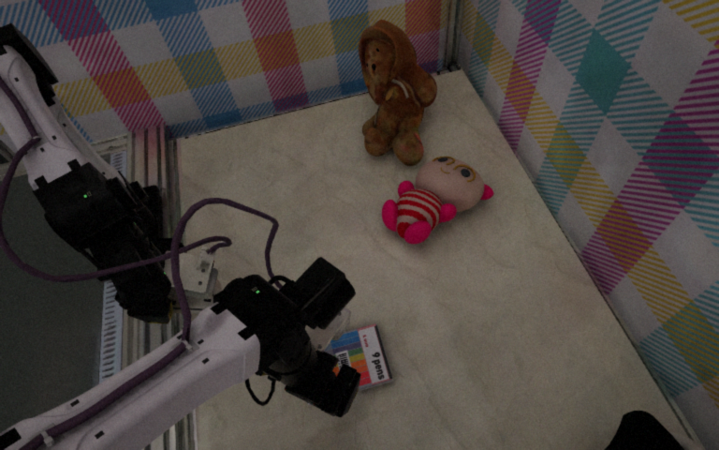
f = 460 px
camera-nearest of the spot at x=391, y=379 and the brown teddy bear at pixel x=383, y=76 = spot at x=391, y=379
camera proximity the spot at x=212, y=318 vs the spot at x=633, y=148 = spot at x=212, y=318
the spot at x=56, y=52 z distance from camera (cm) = 91.8
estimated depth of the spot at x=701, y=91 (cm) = 50.4
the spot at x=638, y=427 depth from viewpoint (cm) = 55.3
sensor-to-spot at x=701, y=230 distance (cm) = 55.4
